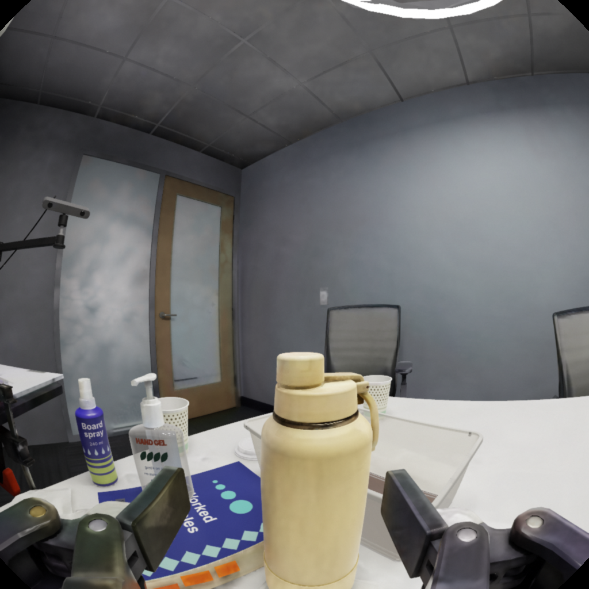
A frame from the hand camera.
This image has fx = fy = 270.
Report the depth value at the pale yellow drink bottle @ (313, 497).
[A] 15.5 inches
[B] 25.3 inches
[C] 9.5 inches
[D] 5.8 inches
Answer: [D] 5.8 inches
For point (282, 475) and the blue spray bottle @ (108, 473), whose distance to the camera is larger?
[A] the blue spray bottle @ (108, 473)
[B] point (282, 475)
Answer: [A] the blue spray bottle @ (108, 473)
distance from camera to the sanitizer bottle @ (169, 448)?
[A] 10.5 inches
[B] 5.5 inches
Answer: [A] 10.5 inches
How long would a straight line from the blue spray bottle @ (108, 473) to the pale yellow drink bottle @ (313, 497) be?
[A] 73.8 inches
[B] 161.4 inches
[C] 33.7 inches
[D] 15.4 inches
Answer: [D] 15.4 inches
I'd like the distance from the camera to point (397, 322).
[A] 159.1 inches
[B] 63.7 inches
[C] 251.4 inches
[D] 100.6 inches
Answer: [B] 63.7 inches
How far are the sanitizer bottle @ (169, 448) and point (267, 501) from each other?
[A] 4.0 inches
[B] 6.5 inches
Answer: [B] 6.5 inches
